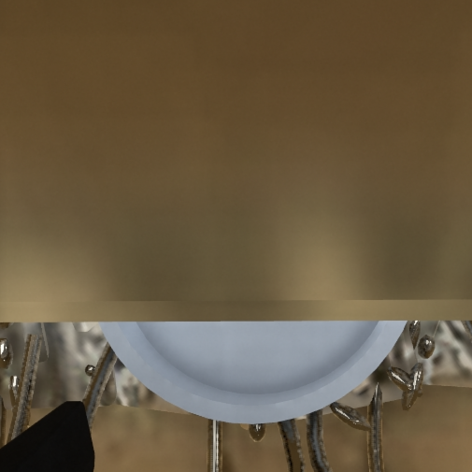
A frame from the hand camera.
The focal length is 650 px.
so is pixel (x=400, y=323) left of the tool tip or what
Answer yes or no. No.
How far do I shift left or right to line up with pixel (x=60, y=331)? Left by 54 mm.
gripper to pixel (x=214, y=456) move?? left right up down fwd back Left by 20 mm, down by 33 mm, forward by 22 mm.
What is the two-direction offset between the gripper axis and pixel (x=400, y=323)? Right by 17 mm, up by 14 mm.
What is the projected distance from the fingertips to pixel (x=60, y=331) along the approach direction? Approx. 33 mm.
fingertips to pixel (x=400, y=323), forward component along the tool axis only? Approx. 8 mm.
